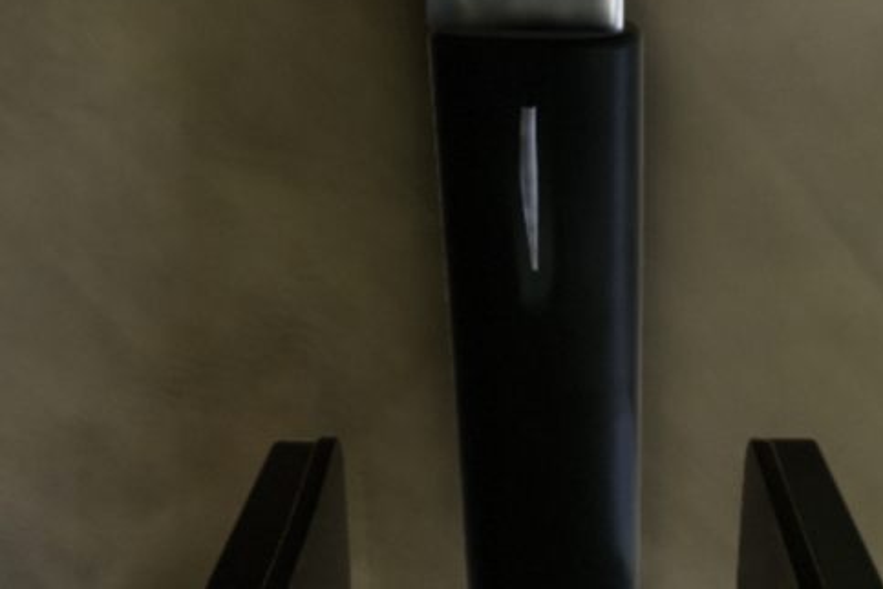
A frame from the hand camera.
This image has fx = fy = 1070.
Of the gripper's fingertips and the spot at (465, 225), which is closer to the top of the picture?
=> the spot at (465, 225)
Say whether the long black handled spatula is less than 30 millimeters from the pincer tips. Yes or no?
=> no
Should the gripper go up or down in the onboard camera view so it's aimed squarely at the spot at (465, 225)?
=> up
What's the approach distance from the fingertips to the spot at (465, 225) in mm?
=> 30 millimeters
